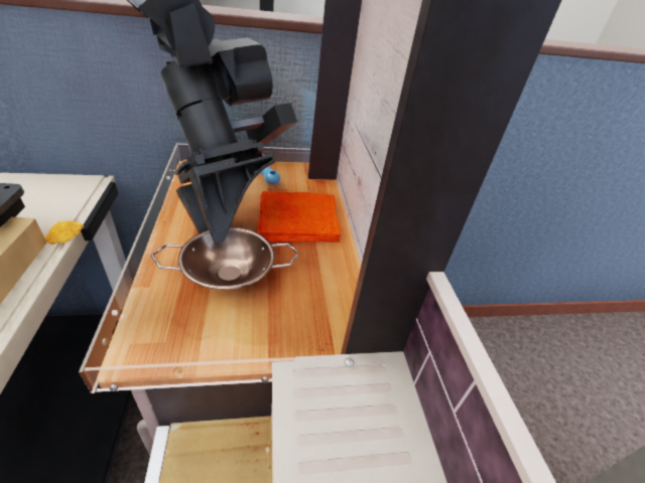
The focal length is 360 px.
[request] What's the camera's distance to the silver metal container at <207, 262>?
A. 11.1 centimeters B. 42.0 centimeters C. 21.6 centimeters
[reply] B
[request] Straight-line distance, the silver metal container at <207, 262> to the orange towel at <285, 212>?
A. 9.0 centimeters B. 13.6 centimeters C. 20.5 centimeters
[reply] B
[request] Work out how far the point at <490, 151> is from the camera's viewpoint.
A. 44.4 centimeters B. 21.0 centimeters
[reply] B
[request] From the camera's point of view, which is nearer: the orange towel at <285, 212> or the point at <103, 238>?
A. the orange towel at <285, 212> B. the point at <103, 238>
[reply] A
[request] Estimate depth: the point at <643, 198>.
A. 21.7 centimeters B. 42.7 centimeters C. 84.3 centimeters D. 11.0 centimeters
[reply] C
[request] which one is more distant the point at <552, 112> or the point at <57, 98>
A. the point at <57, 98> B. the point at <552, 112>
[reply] B
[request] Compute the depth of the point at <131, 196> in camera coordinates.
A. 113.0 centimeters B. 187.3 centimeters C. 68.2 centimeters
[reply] C
